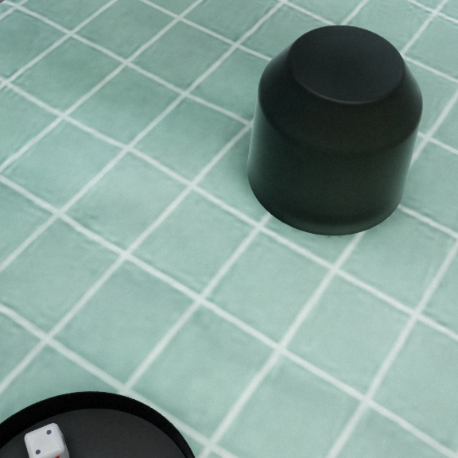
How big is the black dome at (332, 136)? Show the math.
True size ≈ 8.9 cm
Edges: (313, 233), (354, 26)
Size in pixels = sqrt((354 - 313)^2 + (233 - 26)^2) = 211 px
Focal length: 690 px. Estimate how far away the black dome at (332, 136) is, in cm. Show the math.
Depth = focal length * true size / size in pixels = 690 * 8.9 / 211 = 29.1 cm
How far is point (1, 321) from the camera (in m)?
0.272
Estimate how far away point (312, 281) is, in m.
0.292
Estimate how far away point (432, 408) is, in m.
0.263
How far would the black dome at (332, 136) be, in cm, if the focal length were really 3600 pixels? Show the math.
Depth = focal length * true size / size in pixels = 3600 * 8.9 / 211 = 151.8 cm
